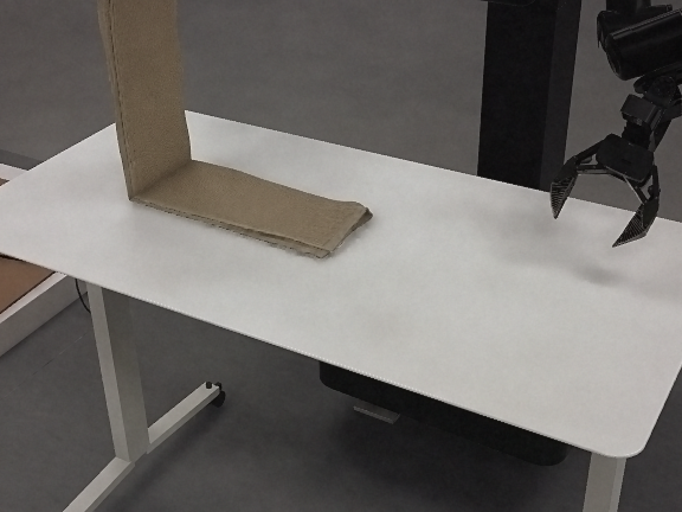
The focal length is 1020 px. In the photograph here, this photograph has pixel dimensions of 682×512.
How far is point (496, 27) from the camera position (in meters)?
2.12

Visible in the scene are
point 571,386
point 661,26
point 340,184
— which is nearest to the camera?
point 571,386

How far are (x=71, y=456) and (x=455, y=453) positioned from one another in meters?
0.89

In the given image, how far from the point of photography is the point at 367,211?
1685 mm

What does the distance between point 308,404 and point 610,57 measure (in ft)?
4.13

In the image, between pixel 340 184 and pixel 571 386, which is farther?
pixel 340 184

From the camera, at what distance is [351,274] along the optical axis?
155.1 cm

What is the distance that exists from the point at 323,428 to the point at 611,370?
118.2cm

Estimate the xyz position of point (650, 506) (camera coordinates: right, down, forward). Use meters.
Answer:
(0.665, 0.538, 2.192)

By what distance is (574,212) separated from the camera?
170.5cm

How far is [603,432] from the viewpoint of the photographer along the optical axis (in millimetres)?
1237

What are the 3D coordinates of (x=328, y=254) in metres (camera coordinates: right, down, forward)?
(-0.020, -0.003, 1.602)

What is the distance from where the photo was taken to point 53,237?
1.66 meters

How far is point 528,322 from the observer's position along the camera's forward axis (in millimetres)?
1435

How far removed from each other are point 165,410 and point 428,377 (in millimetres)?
1297

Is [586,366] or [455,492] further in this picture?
[455,492]

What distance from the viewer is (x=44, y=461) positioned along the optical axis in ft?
7.69
